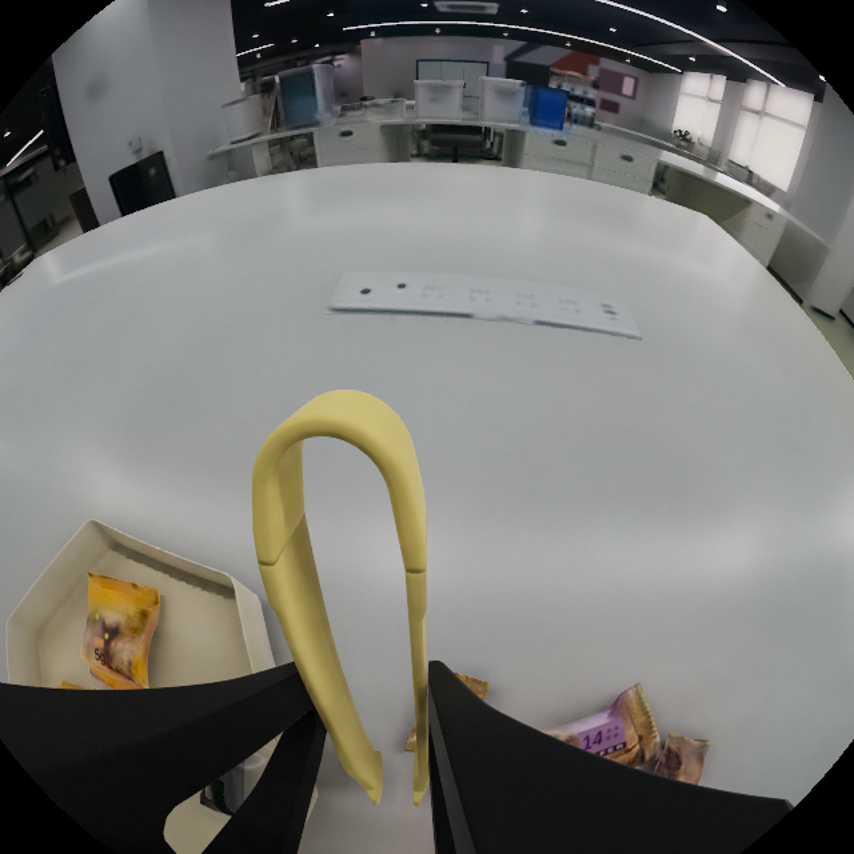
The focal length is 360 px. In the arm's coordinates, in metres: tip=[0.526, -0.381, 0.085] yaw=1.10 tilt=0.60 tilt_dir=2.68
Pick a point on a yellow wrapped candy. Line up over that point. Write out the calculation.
Yellow wrapped candy: pixel (123, 667)
Spot straight below the gripper: (403, 671)
Gap right in the picture ≈ -0.139 m
Gap up in the picture ≈ -0.026 m
Picture right, in the arm's axes = (cos(yaw), sin(yaw)) = (cos(1.10), sin(1.10)) = (0.454, 0.891)
Picture up, in the arm's axes = (-sin(yaw), cos(yaw)) = (-0.891, 0.454)
Move = gap right × picture right + gap up × picture up = -0.139 × (0.454, 0.891) + (-0.026) × (-0.891, 0.454) = (-0.040, -0.136) m
New position = tip + move = (0.526, -0.381) + (-0.040, -0.136) = (0.486, -0.517) m
Length of the move = √((-0.040)² + (-0.136)²) = 0.142 m
Lined up before the move (within 0.02 m)? 0.142 ≥ 0.02, so no
